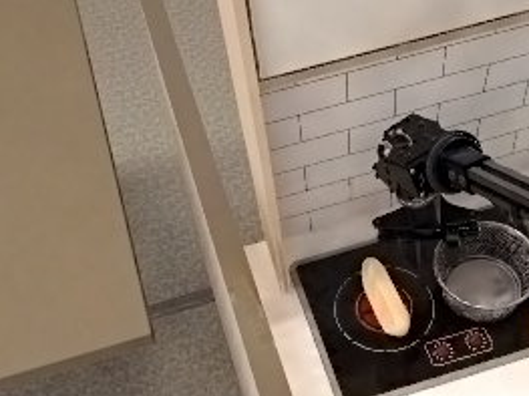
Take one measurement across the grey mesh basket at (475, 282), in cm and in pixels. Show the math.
Actual span ≈ 10.0 cm
Edges: (442, 293), (524, 254)
Span in the image = sqrt((524 - 442)^2 + (293 - 254)^2) = 91 px
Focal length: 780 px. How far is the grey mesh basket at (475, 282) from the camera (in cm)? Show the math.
Depth = focal length * actual span / span in the image = 780 * 10.0 / 91 = 85.7 cm
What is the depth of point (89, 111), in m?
1.027
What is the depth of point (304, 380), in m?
0.801
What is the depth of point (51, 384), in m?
1.582
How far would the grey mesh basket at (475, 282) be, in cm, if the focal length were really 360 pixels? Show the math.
Depth = focal length * actual span / span in the image = 360 * 10.0 / 91 = 39.6 cm
